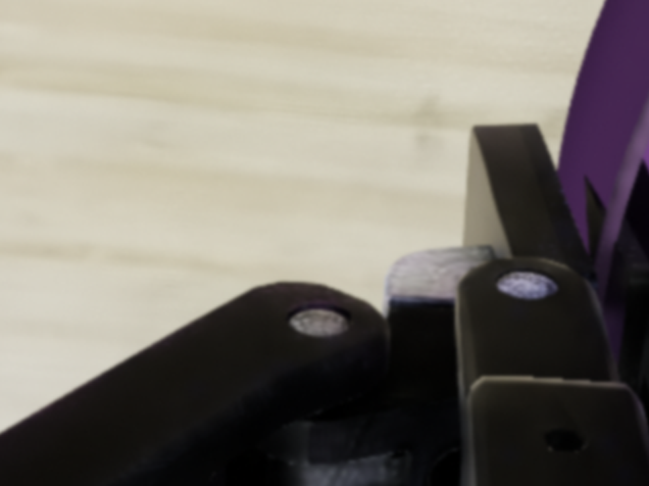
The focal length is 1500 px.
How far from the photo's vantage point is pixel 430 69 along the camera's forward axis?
0.406 meters

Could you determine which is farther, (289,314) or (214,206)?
(214,206)

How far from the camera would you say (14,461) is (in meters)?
0.104

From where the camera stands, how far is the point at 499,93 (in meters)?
0.410

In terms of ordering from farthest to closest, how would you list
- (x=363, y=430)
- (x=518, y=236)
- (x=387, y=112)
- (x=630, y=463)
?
(x=387, y=112) → (x=518, y=236) → (x=363, y=430) → (x=630, y=463)

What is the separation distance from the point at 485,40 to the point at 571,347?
29.2 centimetres

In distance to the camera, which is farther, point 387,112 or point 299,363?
point 387,112

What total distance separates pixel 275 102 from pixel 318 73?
14 millimetres

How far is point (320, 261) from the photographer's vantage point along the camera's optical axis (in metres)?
0.433

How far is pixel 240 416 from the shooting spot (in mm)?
111

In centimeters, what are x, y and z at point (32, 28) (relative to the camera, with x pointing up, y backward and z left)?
(5.7, -39.5, 7.8)

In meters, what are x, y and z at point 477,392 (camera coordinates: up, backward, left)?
(-0.010, -0.105, -0.011)

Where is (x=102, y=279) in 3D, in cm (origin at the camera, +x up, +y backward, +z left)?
(-1.1, -43.3, 6.4)

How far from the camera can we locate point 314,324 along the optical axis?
0.122 meters

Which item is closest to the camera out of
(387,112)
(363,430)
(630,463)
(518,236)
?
(630,463)

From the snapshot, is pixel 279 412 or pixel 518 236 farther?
pixel 518 236

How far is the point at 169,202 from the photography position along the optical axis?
422 mm

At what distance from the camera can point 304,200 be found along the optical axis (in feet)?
1.390

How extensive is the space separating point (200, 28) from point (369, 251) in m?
0.083

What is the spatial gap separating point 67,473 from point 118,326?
34.1cm

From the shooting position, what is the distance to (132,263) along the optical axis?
43.1cm

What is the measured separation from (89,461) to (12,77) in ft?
1.022

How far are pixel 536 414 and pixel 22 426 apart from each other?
0.119ft
